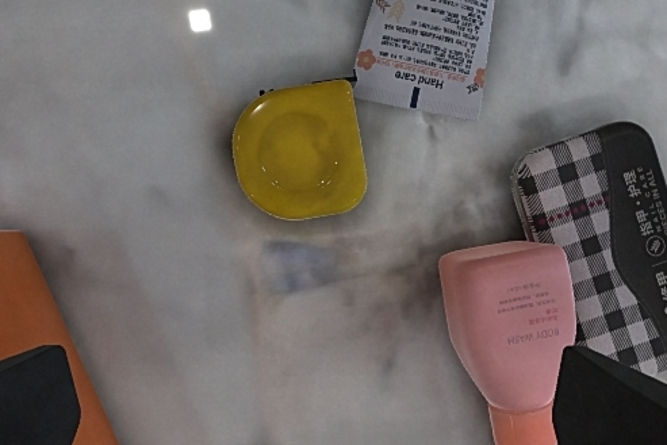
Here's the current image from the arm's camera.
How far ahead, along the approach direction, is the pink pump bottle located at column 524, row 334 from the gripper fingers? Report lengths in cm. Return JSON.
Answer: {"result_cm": 9.5}
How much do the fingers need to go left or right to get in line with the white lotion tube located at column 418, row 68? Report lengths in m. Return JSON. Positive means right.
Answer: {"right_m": 0.031}
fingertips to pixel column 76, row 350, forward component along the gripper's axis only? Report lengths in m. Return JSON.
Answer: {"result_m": 0.107}
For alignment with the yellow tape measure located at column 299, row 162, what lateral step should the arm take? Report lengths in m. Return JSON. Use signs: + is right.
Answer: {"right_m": -0.015}
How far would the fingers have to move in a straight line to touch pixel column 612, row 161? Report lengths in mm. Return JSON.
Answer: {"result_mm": 177}
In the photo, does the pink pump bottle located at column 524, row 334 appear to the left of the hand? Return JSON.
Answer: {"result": false}
